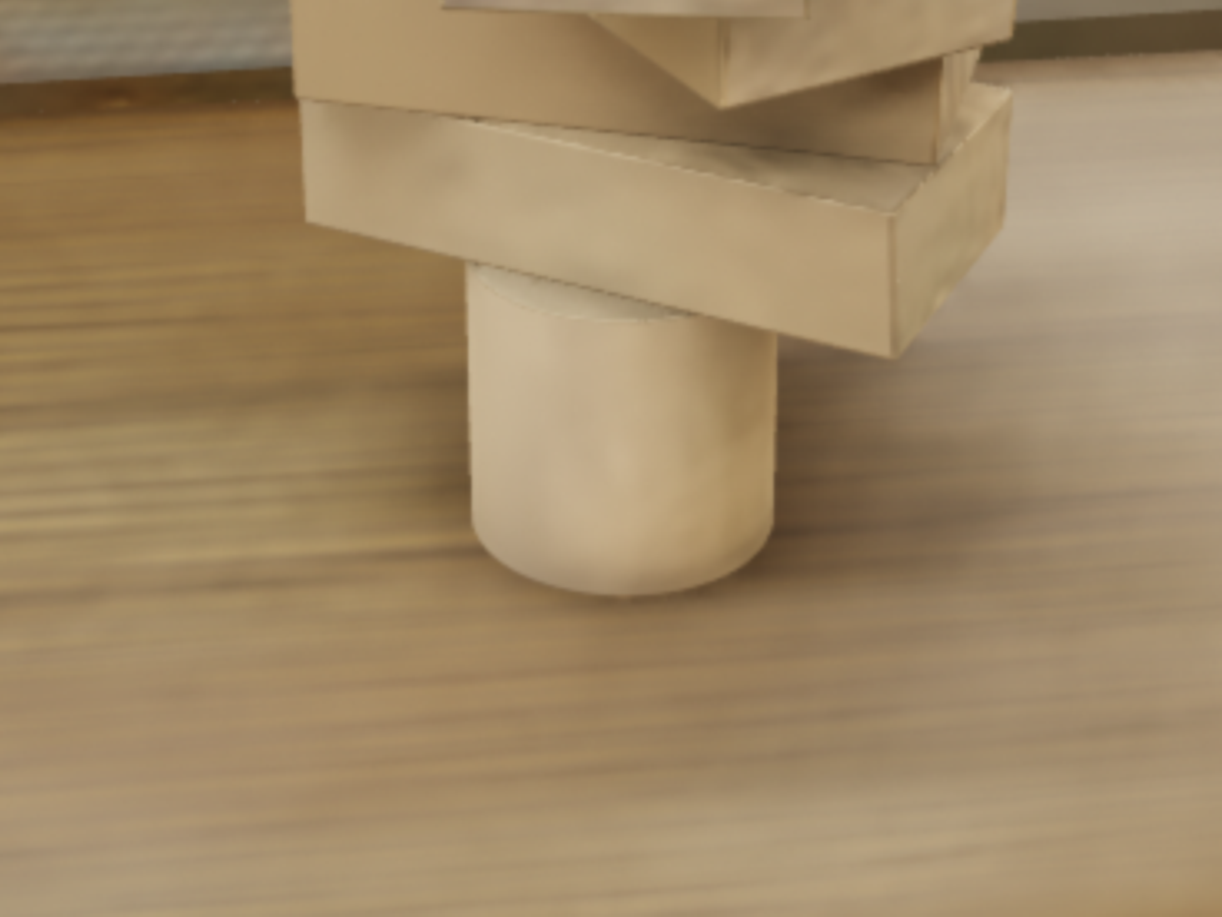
Distance of the wooden cylinder at (589, 446) relative to the wooden block at (778, 207)?
1. 0.032 meters
2. 0.016 meters
=> 1
Depth of the wooden cylinder at (589, 446) from the viewer?
1. 0.323 meters
2. 0.477 meters
=> 1
Depth estimate for the wooden block at (778, 207), please.
1. 0.308 meters
2. 0.167 meters
=> 1
How far should the jaws open to grab the wooden cylinder at (589, 446)?
1. 0.059 meters
2. 0.029 meters
3. 0.014 meters
4. 0.007 meters
=> 2
